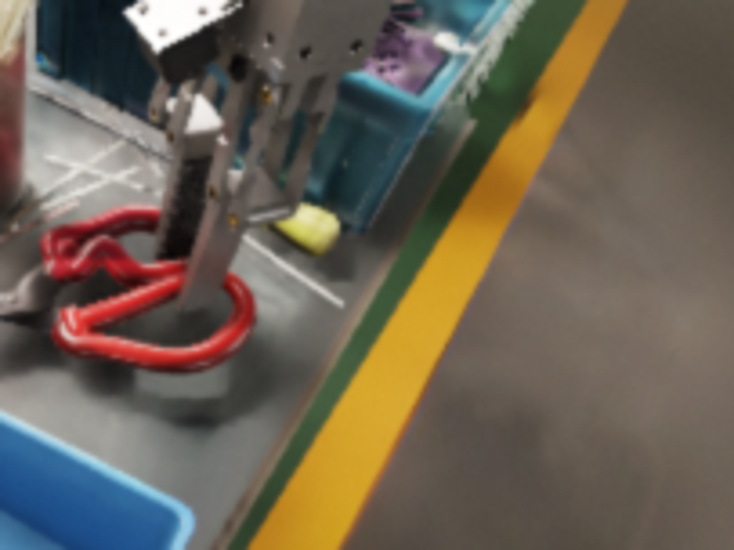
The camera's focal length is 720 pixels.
Operator: Say which is nearer to the lens: the spot at pixel (16, 19) or the spot at pixel (240, 12).
Robot: The spot at pixel (240, 12).
Operator: How far off is the spot at pixel (16, 23) from whoever took this picture? Measure in centimeters. Round it.
Robot: 36 cm.
Operator: Is the distance from the camera to the spot at pixel (146, 182) smaller than the distance from the camera to the spot at pixel (218, 74)?
Robot: Nope.
